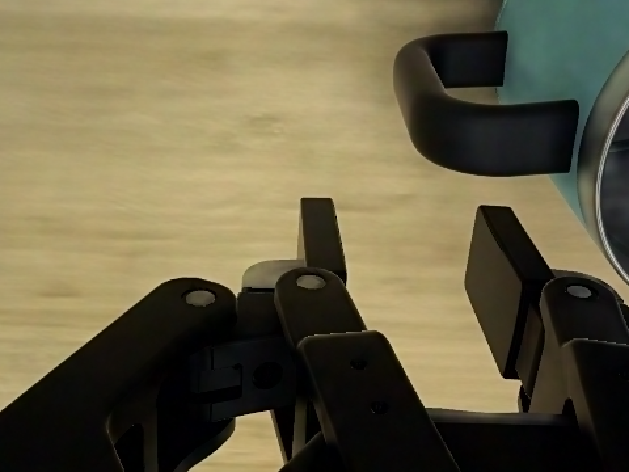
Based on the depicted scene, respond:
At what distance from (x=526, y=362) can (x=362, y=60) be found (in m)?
0.166

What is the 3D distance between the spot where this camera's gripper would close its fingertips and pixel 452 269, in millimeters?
154

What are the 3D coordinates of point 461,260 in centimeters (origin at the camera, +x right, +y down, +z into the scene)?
(6.2, 1.0, 32.1)

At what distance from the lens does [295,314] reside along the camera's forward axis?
0.384ft

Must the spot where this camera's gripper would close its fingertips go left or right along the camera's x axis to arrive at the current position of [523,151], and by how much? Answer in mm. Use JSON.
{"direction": "right", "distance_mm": 32}

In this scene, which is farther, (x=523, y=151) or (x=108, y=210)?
(x=108, y=210)

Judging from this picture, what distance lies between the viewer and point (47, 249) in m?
0.314

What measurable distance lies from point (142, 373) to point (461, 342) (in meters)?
0.258

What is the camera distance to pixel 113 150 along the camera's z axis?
11.52 inches

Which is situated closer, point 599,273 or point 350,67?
point 350,67

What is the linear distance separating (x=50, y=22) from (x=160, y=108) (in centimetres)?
4.9

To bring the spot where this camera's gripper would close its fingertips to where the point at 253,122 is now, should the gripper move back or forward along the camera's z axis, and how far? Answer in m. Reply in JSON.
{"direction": "forward", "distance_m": 0.114}

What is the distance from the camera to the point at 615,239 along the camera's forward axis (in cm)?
21.1

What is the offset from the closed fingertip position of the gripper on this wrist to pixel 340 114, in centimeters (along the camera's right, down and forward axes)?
(-1.0, -4.7, 11.3)

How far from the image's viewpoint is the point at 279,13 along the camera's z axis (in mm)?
269

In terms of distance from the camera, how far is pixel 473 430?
99 millimetres

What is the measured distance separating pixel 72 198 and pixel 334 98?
0.371 feet

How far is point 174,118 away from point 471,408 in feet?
0.637

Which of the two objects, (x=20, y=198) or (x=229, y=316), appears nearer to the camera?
(x=229, y=316)

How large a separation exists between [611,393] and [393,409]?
0.028 m

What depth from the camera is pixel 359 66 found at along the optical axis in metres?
0.279

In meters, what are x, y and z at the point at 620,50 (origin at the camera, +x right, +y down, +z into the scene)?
(0.070, -0.043, 0.177)

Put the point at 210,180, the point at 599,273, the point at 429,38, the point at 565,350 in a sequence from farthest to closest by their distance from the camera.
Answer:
the point at 599,273, the point at 210,180, the point at 429,38, the point at 565,350

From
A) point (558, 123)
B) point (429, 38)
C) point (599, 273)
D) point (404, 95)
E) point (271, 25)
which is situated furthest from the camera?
point (599, 273)

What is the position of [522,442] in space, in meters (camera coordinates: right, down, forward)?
(0.026, 0.026, 0.097)

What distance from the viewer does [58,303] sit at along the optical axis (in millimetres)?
327

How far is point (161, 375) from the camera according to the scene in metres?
0.106
